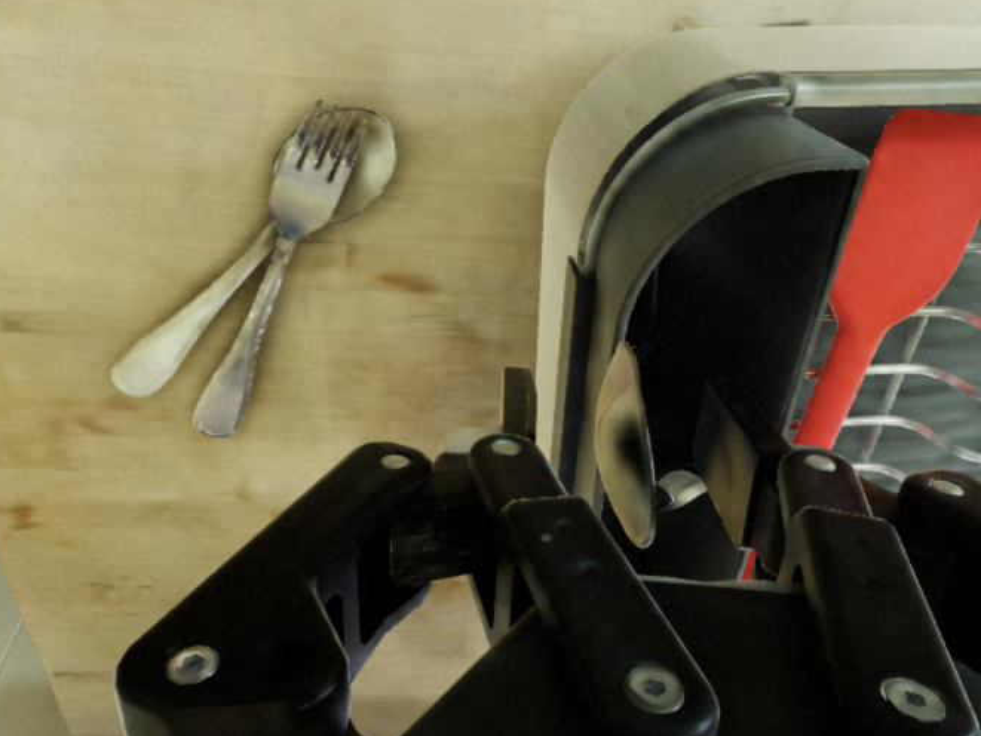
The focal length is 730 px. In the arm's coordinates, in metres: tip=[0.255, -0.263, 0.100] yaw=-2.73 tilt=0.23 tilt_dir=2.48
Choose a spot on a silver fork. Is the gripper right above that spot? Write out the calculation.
Silver fork: pixel (309, 211)
Going straight down, the gripper lands at: (608, 388)
Error right in the picture ≈ -0.090 m
Error up in the picture ≈ -0.023 m (measured parallel to the ground, though from here the point appears above the landing spot)
Picture right, in the arm's axes = (cos(yaw), sin(yaw)) = (cos(-2.73), sin(-2.73)) = (-0.916, -0.400)
Picture up, in the arm's axes = (-sin(yaw), cos(yaw)) = (0.400, -0.916)
Move = error right · picture right + error up · picture up = -0.090 · (-0.916, -0.400) + (-0.023) · (0.400, -0.916) = (0.073, 0.057) m
New position = tip + move = (0.255, -0.263) + (0.073, 0.057) = (0.328, -0.206) m
Length of the move = √(0.073² + 0.057²) = 0.093 m
Lined up (within 0.02 m)? 0.093 ≥ 0.02, so no
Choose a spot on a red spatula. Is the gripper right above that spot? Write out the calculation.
Red spatula: pixel (923, 150)
Going straight down, the gripper lands at: (608, 388)
Error right in the picture ≈ 0.138 m
Error up in the picture ≈ 0.023 m
Picture right, in the arm's axes = (cos(yaw), sin(yaw)) = (cos(-2.73), sin(-2.73)) = (-0.916, -0.400)
Picture up, in the arm's axes = (-sin(yaw), cos(yaw)) = (0.400, -0.916)
Move = error right · picture right + error up · picture up = 0.138 · (-0.916, -0.400) + 0.023 · (0.400, -0.916) = (-0.117, -0.076) m
New position = tip + move = (0.255, -0.263) + (-0.117, -0.076) = (0.138, -0.339) m
Length of the move = √((-0.117)² + (-0.076)²) = 0.140 m
Lined up (within 0.02 m)? 0.140 ≥ 0.02, so no
